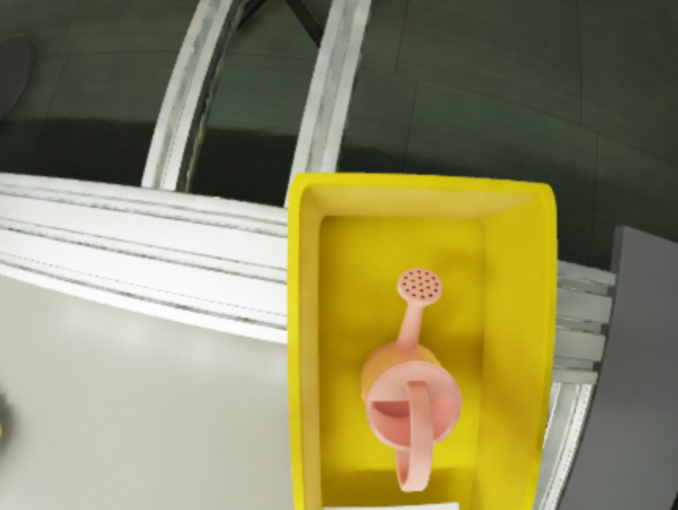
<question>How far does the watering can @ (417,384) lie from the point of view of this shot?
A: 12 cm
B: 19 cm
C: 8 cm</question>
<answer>B</answer>
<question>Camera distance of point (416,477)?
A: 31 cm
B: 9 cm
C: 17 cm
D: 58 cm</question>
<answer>C</answer>
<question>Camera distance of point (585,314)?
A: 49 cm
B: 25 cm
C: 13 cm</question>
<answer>B</answer>
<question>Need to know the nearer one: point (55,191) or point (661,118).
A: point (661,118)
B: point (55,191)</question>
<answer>B</answer>
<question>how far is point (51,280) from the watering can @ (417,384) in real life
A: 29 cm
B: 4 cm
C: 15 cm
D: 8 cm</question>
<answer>A</answer>
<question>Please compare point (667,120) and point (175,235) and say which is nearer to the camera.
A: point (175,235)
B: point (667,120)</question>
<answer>A</answer>
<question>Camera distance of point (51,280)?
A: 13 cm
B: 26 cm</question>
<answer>B</answer>
